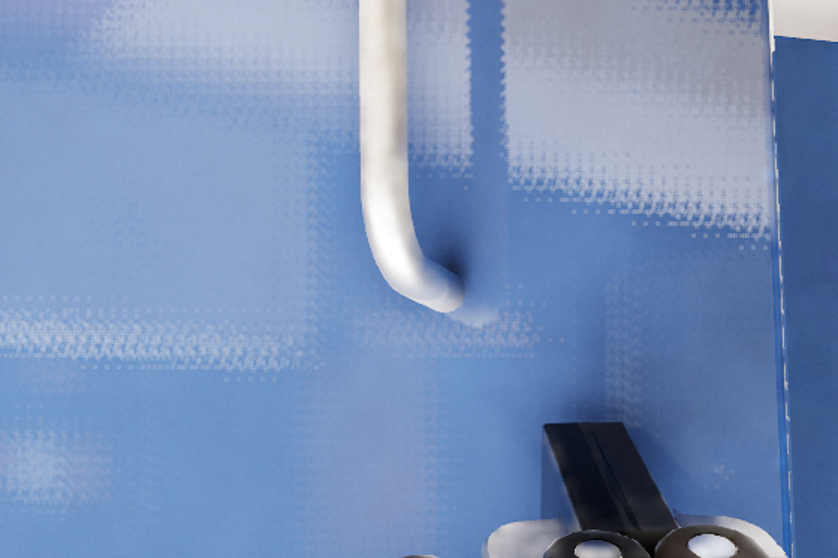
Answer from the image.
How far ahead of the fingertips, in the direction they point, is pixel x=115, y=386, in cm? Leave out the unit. 4.2
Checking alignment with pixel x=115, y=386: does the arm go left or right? left
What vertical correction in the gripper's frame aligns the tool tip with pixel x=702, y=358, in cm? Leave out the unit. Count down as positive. -1.7
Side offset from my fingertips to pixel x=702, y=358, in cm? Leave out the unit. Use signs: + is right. 1.9
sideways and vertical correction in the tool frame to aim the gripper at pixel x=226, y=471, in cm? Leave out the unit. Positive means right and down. (-5.6, 1.1)
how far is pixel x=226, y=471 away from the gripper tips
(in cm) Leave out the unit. 6.3
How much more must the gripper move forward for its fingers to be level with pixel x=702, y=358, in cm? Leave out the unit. 0.7
